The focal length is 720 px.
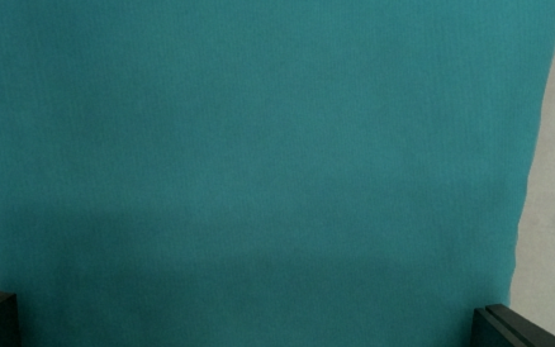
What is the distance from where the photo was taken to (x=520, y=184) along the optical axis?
0.130 metres

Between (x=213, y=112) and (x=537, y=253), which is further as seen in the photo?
(x=537, y=253)

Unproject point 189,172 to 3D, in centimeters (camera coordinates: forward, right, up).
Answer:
(12.1, -1.5, 0.0)

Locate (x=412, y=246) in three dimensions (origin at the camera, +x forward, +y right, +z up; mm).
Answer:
(127, 23, -13)

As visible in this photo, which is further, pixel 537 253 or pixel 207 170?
pixel 537 253

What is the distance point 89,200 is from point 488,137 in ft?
0.221

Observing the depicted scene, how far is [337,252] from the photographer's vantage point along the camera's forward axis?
127 mm

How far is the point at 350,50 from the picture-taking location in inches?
4.62

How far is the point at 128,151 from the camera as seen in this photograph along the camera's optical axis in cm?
12.0

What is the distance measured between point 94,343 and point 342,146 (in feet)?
0.185

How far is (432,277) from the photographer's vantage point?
5.08 inches

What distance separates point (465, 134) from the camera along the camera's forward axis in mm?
119

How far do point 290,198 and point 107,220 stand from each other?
32 mm

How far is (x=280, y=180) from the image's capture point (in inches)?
4.87

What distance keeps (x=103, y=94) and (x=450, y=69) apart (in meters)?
0.056

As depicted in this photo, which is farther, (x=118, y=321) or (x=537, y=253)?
(x=537, y=253)

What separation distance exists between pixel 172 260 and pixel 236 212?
0.047 ft

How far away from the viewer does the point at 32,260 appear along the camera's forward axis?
0.123 metres

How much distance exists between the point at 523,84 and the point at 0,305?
3.70 inches

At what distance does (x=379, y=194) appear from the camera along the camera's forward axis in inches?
4.91

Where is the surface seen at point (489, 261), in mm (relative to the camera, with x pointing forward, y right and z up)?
(130, 38, -16)
